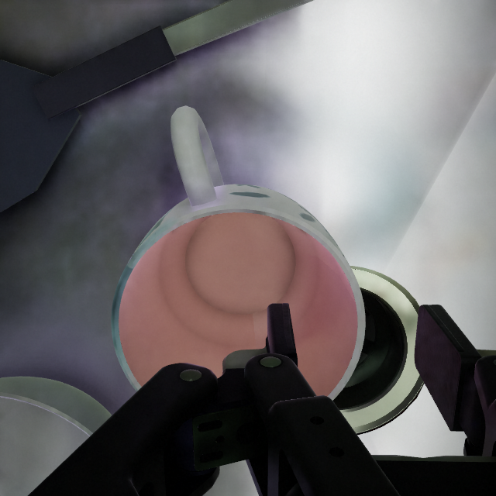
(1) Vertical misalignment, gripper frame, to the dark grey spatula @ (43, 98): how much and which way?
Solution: up 7.1 cm
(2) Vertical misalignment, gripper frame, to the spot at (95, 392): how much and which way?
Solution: down 9.7 cm
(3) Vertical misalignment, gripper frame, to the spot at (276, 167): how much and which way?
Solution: up 3.6 cm
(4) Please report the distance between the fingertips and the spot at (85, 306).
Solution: 18.1 cm
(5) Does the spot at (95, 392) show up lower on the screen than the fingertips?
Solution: yes
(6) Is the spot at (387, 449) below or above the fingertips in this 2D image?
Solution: below
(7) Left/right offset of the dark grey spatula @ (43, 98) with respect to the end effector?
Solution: left 13.5 cm
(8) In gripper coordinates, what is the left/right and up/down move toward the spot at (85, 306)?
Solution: left 12.7 cm, down 4.3 cm
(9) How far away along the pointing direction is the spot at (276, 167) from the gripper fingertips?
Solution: 12.3 cm
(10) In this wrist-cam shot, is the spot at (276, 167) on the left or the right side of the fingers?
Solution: left
